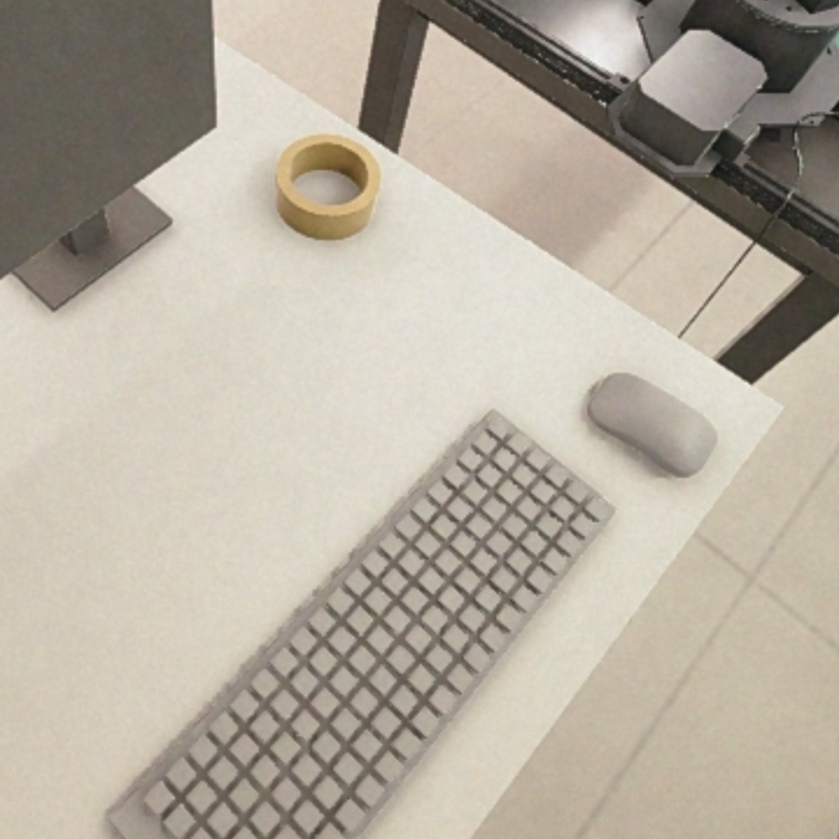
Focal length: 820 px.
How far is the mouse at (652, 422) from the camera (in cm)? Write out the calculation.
Physical span ≈ 5.4 cm
Opposite edges: (635, 449), (672, 394)
Span in pixels = √((672 - 635)² + (449 - 394)²) = 66 px
Depth = focal length · physical span / span in pixels = 820 · 5.4 / 66 = 67.1 cm
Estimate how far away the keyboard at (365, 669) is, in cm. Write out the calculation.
Physical span ≈ 12.3 cm
Opposite edges: (302, 610), (438, 738)
Span in pixels = √((438 - 302)² + (738 - 610)²) = 187 px
Depth = focal length · physical span / span in pixels = 820 · 12.3 / 187 = 53.9 cm
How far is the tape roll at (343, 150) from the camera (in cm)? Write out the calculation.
Physical span ≈ 10.2 cm
Opposite edges: (327, 132), (327, 239)
Span in pixels = 239 - 132 = 107 px
Depth = focal length · physical span / span in pixels = 820 · 10.2 / 107 = 78.2 cm
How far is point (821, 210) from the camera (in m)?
0.750
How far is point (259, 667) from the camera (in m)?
0.560
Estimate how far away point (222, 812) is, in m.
0.514
